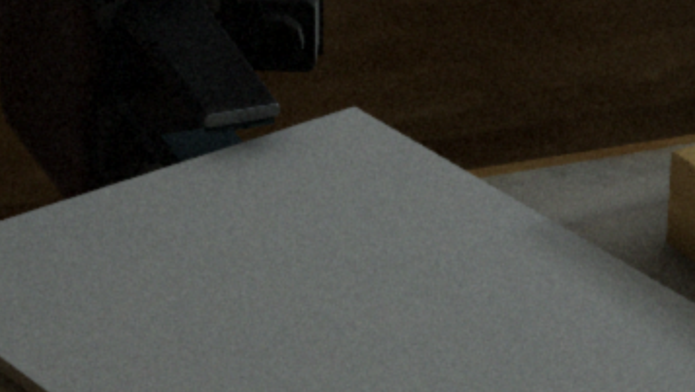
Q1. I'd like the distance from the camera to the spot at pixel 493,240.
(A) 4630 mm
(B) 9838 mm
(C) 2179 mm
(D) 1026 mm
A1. (D)

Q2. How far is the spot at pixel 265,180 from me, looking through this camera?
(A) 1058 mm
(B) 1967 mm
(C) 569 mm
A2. (A)

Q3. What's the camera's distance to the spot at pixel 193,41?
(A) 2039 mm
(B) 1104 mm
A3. (B)

